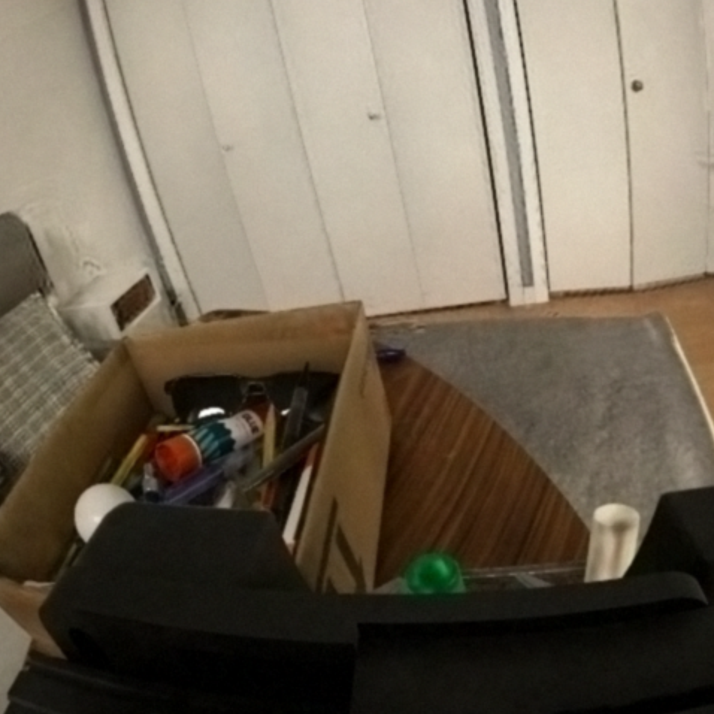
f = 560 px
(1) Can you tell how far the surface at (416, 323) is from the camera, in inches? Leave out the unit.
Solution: 61.3
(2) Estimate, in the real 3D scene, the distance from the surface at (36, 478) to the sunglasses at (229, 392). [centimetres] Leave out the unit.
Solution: 14.8
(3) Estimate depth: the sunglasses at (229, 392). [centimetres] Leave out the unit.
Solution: 38.7
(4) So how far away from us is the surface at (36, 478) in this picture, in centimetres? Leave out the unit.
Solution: 30.9
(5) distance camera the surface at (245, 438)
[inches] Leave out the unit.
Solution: 15.1
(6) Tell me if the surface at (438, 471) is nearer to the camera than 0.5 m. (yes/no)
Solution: Yes.
